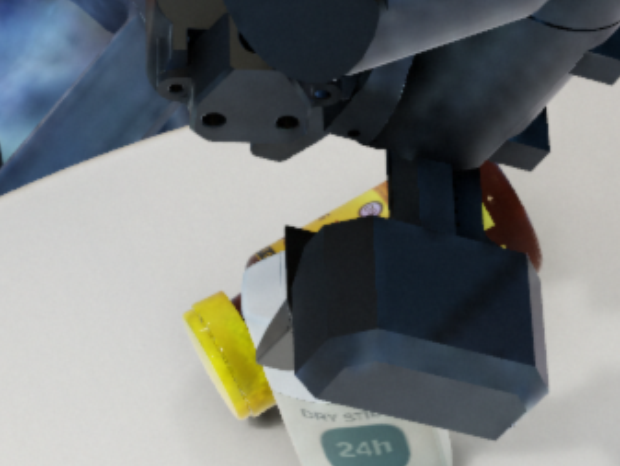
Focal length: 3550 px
**Question:** I want the depth gap: how far behind the spot at pixel column 608, row 61 is the spot at pixel column 262, row 398?
(a) 32.1 centimetres
(b) 11.2 centimetres
(c) 22.6 centimetres
(d) 15.9 centimetres
**Answer:** c

**Question:** Ranking the spot at pixel column 144, row 89 and the spot at pixel column 195, row 100 by distance from the camera, which comes out farther?
(a) the spot at pixel column 144, row 89
(b) the spot at pixel column 195, row 100
**Answer:** a

**Question:** From where this photo was taken, how far away is the spot at pixel column 438, row 417?
(a) 88.2 centimetres
(b) 42.9 centimetres
**Answer:** a

**Question:** Quick check: how far is the spot at pixel column 608, row 61 from the spot at pixel column 262, row 398?
(a) 26.0 centimetres
(b) 53.5 centimetres
**Answer:** a

**Question:** Range to the spot at pixel column 197, row 150?
(a) 118.6 centimetres
(b) 236.5 centimetres
**Answer:** a

